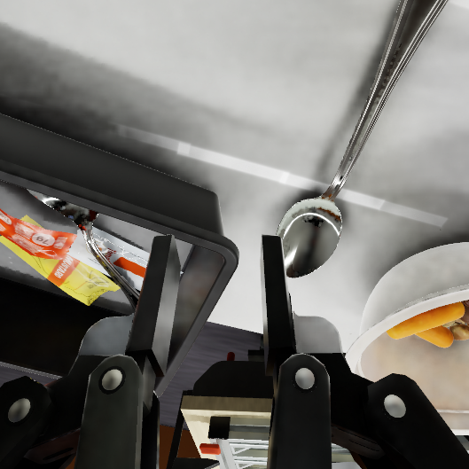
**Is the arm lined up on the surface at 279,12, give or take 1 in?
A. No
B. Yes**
A

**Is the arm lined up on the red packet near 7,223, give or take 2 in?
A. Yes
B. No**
B

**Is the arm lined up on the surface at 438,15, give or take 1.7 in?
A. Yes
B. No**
B

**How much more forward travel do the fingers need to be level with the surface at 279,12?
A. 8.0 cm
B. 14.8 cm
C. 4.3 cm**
A

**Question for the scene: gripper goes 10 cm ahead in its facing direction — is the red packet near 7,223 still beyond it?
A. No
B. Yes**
A

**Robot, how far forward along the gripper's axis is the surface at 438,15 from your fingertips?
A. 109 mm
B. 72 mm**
B

